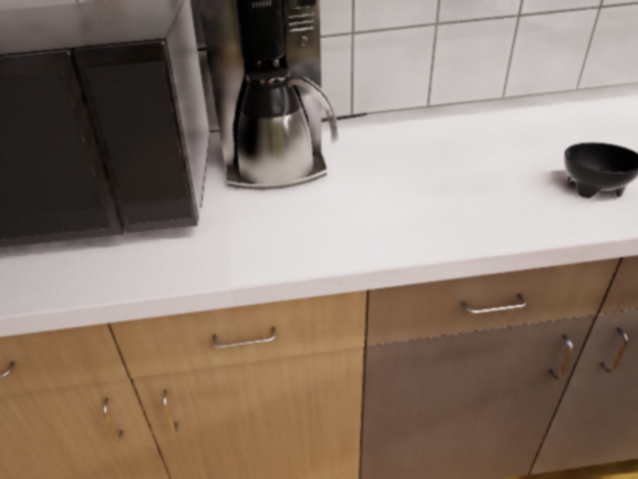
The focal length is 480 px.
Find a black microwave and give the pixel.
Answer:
[81, 88]

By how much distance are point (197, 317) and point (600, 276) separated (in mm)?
694

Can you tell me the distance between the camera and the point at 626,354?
101.7 centimetres

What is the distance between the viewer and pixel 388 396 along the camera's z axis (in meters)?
0.97

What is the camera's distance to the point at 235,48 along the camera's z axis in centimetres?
85.9

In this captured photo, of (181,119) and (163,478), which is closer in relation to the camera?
(181,119)

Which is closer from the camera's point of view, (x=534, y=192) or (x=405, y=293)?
(x=405, y=293)

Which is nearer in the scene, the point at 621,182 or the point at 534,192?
the point at 621,182

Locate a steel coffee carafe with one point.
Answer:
(283, 132)

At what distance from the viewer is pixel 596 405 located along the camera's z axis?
3.645 ft

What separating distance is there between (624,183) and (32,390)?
1073 mm

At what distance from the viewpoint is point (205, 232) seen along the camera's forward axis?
0.83m

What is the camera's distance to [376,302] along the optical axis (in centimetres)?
81.1

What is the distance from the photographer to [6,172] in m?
0.69

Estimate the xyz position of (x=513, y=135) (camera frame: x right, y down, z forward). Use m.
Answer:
(0.434, -0.233, 1.111)

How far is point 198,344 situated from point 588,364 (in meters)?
0.78

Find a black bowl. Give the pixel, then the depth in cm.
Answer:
(585, 159), 93.2 cm

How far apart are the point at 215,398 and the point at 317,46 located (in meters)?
0.69

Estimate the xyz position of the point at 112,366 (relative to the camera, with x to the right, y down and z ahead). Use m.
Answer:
(-0.355, 0.218, 0.790)

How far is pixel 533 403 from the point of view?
1066mm
